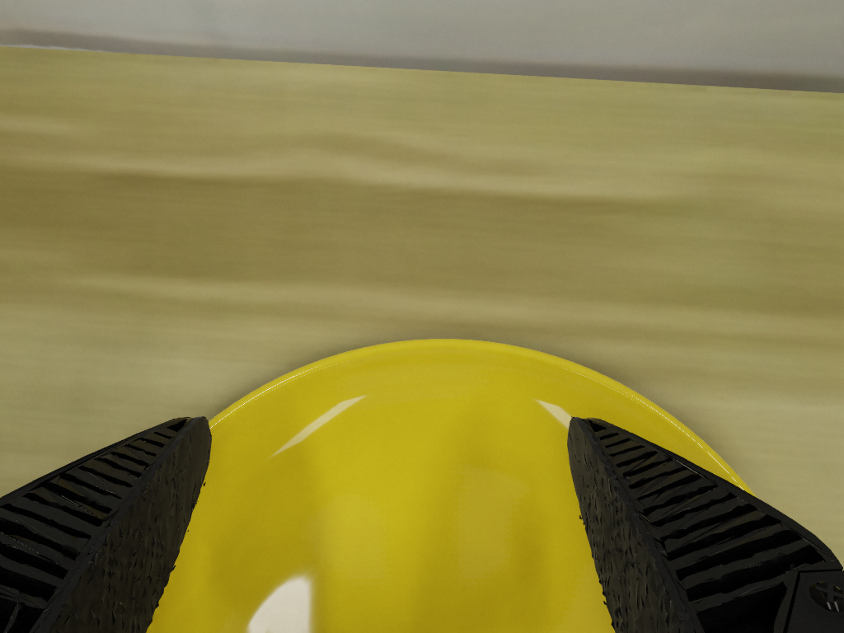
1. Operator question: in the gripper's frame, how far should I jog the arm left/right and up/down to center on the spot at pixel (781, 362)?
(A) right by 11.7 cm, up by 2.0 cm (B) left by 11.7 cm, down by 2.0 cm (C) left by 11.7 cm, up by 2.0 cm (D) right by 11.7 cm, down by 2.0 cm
(D) right by 11.7 cm, down by 2.0 cm
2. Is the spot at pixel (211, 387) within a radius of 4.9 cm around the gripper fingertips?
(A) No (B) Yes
(A) No
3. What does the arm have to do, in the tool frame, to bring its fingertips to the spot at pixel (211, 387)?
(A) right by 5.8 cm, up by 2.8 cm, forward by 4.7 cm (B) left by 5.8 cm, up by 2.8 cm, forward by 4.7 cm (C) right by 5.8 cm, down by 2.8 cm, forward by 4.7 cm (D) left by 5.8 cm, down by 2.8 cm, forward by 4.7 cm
(D) left by 5.8 cm, down by 2.8 cm, forward by 4.7 cm
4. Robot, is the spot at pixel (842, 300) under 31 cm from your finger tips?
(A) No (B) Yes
(B) Yes
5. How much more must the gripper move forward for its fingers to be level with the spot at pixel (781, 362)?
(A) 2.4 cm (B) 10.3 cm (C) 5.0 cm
(C) 5.0 cm
